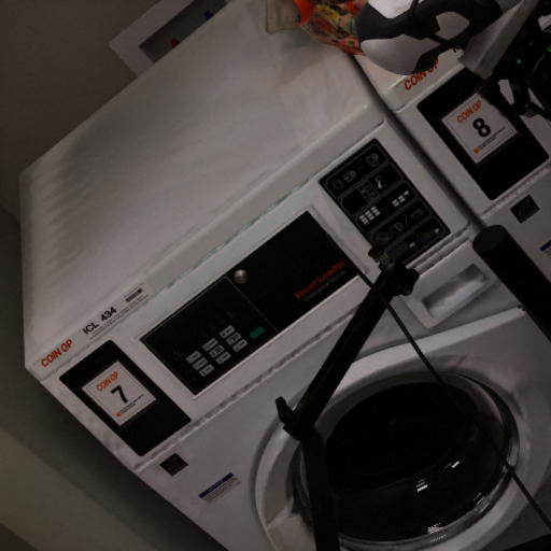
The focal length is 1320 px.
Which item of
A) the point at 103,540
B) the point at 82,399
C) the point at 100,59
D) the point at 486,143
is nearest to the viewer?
the point at 486,143

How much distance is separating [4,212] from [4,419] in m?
0.736

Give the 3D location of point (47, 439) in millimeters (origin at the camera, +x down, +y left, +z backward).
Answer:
(277, 384, -2220)

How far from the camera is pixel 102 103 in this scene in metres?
2.687

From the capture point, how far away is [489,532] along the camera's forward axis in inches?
90.45

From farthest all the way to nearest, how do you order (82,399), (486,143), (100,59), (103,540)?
1. (100,59)
2. (103,540)
3. (82,399)
4. (486,143)

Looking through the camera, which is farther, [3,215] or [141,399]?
[3,215]

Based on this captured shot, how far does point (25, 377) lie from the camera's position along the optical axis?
2307 millimetres

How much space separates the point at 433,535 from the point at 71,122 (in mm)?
1103

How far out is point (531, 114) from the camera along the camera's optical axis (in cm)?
161.4

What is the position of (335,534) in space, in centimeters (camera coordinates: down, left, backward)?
(27.0, -6.2, -137.3)

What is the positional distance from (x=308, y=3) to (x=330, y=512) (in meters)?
0.888

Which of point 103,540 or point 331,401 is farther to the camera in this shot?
point 103,540

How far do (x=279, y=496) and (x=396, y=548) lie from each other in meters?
0.281

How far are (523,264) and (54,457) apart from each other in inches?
54.65

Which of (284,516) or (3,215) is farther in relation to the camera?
(3,215)

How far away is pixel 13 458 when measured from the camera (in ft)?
7.017

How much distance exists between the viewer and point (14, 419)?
7.098 feet

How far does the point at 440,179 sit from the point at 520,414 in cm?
42.4

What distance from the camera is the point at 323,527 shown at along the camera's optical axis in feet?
4.472

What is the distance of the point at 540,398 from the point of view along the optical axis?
2.156m

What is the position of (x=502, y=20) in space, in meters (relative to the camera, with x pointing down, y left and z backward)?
(-0.286, -0.254, -1.478)

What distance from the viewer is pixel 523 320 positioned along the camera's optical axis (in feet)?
6.808
